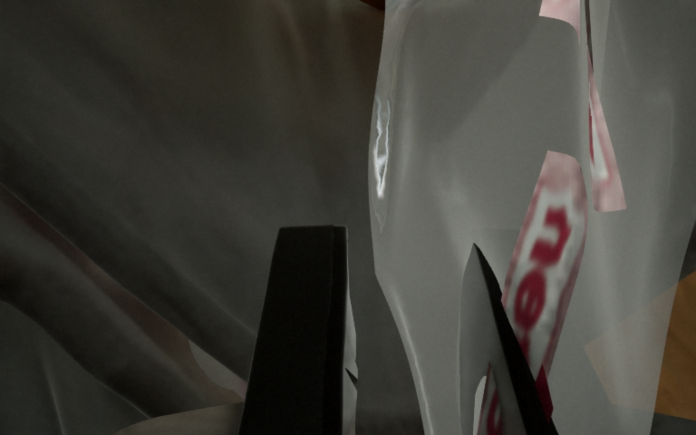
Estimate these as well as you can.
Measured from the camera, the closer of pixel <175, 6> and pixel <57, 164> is pixel <57, 164>.
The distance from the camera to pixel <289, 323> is 2.7 inches.
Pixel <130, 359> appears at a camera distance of 10.8 inches.
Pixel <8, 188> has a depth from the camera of 9.9 inches.
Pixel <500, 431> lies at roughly 2.6 inches from the camera.
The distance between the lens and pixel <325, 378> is 2.5 inches.
